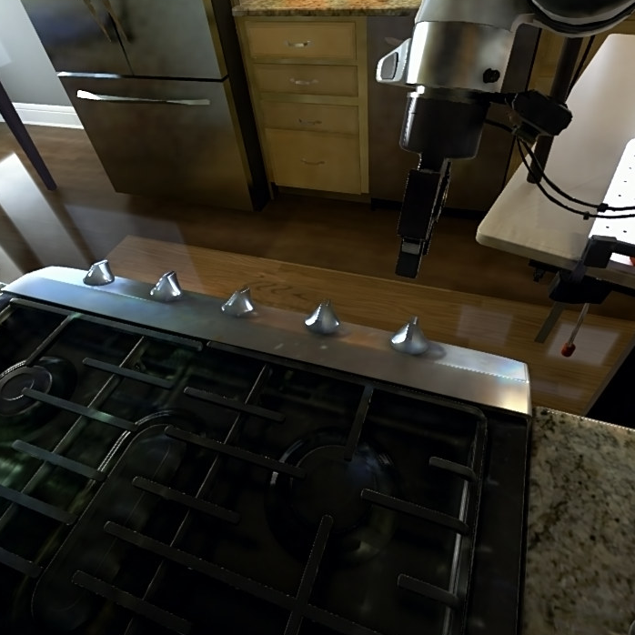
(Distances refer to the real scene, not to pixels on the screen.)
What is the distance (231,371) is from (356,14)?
62.25 inches

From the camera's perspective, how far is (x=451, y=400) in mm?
469

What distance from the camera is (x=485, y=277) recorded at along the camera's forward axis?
1883mm

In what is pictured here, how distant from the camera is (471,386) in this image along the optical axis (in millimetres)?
490

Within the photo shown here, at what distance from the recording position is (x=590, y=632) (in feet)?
1.142

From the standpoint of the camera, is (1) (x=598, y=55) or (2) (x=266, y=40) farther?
(2) (x=266, y=40)

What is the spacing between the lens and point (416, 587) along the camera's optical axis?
36.0 centimetres

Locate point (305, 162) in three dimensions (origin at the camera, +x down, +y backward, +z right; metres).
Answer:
(-0.755, -2.141, -0.059)

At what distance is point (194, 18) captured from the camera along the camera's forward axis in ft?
5.504

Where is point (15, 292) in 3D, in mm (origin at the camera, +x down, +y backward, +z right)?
(-38, -674, -458)

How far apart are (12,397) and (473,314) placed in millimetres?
1563

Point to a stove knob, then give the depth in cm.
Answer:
(414, 336), 53.4 cm

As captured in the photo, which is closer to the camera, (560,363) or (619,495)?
(619,495)

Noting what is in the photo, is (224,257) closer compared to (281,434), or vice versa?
(281,434)

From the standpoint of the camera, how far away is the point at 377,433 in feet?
1.645

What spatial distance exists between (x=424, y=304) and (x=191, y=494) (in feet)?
4.845

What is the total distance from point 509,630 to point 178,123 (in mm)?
2211

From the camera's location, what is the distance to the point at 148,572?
1.405 ft
